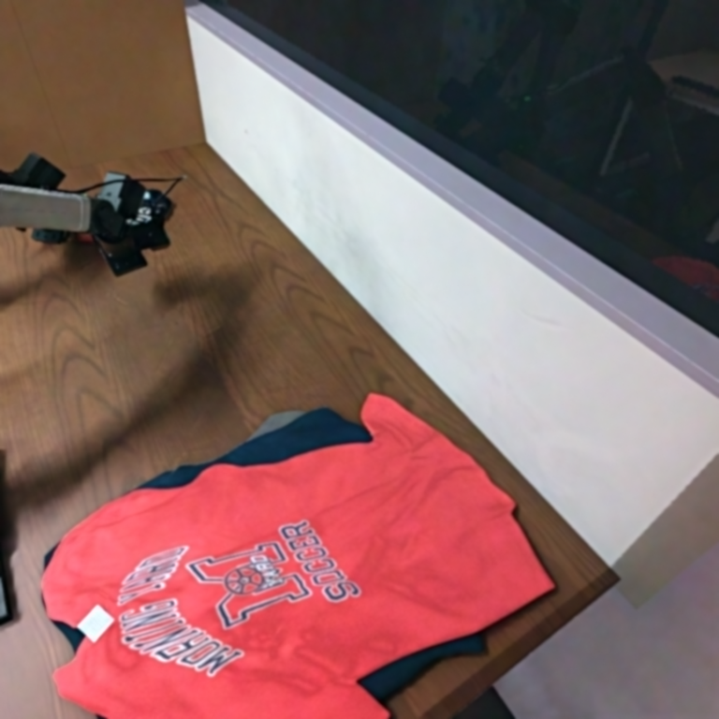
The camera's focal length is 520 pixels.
the dark blue cloth at [274, 449] distance from lens ... 86.1 centimeters
the red shirt at [371, 537] distance from lens ... 75.3 centimeters
the grey cloth at [282, 421] distance from lens ... 91.9 centimeters
point [176, 272] distance from lens ... 121.2 centimeters
point [88, 292] distance from lens ... 114.9 centimeters
